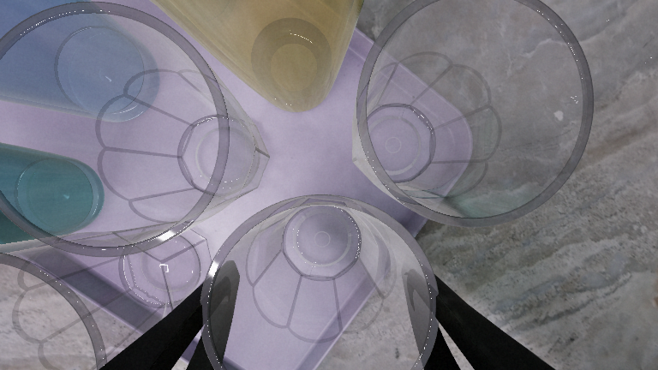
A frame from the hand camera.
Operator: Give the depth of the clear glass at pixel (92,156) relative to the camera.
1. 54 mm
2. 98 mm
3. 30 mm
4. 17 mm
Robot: 2
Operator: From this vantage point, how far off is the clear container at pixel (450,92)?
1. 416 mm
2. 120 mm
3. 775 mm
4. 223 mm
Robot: 2
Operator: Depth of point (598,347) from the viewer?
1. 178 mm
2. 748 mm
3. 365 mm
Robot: 1
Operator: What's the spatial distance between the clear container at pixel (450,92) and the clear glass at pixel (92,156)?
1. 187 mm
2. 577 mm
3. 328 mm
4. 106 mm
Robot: 1
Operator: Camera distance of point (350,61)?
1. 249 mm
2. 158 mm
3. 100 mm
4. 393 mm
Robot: 2
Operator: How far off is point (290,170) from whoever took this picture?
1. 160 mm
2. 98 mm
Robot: 1
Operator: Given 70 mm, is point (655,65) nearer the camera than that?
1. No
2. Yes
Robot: 1
